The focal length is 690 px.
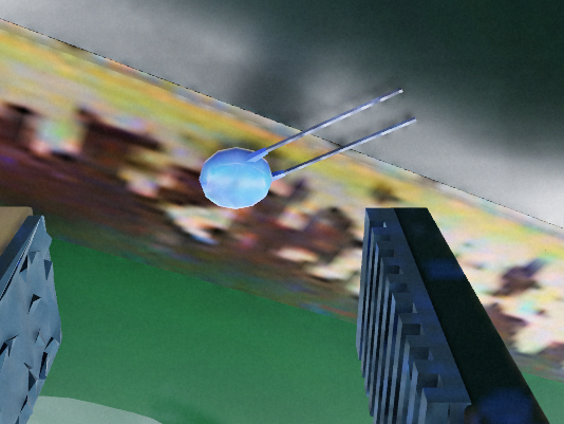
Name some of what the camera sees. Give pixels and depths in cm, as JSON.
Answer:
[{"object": "loose blue component", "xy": [236, 169], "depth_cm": 11.7}]

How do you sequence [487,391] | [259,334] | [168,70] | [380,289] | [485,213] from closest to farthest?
[487,391], [380,289], [168,70], [485,213], [259,334]

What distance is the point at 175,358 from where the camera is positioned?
0.18m

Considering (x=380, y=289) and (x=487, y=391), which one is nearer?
(x=487, y=391)

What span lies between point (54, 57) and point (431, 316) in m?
0.07

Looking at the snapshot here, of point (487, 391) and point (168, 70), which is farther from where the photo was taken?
point (168, 70)

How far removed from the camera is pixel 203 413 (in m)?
0.20

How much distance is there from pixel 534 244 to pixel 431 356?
0.08 metres

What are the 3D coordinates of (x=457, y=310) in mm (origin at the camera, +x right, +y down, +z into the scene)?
(19, 11, 76)

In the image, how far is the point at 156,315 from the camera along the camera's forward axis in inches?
6.49

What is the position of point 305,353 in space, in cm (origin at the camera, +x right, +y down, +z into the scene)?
(0.6, 3.7, 17.8)

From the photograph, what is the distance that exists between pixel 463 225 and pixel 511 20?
0.04 meters

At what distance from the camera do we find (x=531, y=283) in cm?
14.8

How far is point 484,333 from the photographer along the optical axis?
0.07m

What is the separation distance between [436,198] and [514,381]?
0.216 feet

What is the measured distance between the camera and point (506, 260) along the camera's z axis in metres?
0.14

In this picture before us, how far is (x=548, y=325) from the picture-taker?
6.28 inches

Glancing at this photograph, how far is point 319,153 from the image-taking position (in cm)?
12.0
